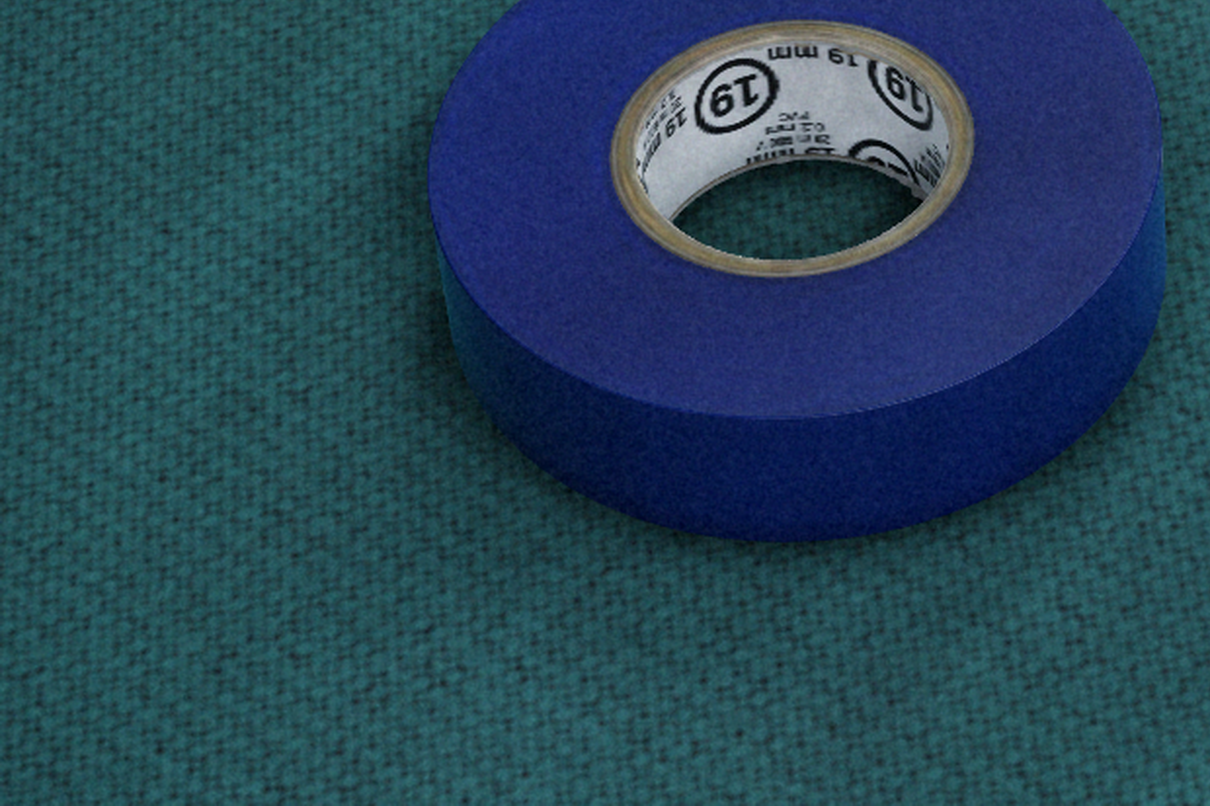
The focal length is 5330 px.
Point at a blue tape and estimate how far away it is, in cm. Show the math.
Pixel: (750, 395)
Edges: (433, 232), (1164, 208)
Span in pixels = sqrt((1164 - 433)^2 + (232 - 208)^2) = 731 px
Real span ≈ 7.4 cm
Depth = focal length * real span / span in pixels = 5330 * 7.4 / 731 = 54.0 cm
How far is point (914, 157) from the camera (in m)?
0.561
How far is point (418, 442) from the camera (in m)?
0.546
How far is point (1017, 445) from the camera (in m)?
0.531
